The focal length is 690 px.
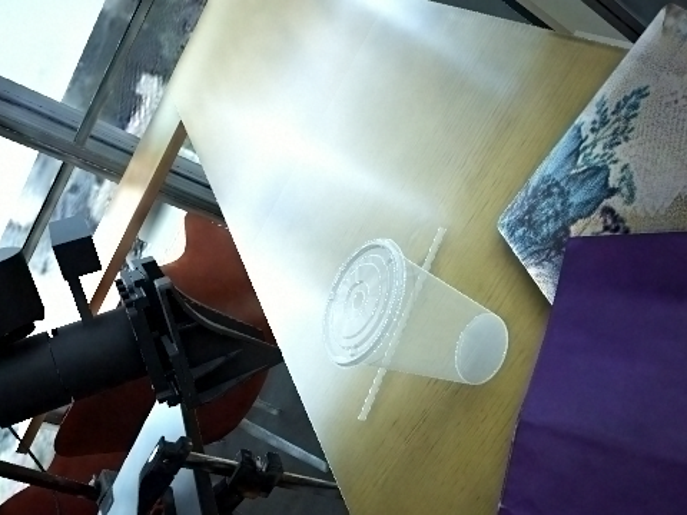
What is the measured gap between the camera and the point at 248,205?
1.162m

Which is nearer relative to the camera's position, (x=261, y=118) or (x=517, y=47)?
(x=517, y=47)

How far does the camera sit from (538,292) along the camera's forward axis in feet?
1.696

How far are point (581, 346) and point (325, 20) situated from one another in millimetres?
885

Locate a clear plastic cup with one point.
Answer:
[431, 328]

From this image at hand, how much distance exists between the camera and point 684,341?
0.374 m

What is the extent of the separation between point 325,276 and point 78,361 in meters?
0.371

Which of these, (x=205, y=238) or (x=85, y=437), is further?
(x=205, y=238)

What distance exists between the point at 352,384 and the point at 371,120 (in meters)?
0.355

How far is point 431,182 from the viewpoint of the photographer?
0.703 m

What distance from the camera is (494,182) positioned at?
24.13 inches

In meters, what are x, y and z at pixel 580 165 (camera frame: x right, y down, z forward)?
(0.177, -0.069, 0.504)

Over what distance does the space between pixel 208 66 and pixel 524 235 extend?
1.443 meters

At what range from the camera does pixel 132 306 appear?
1.653ft

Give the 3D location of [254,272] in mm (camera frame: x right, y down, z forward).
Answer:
(-132, 22, 1030)

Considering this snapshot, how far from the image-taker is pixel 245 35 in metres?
1.598

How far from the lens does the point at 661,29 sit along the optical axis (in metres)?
0.478

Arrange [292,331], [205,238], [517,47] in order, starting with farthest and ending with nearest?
[205,238], [292,331], [517,47]
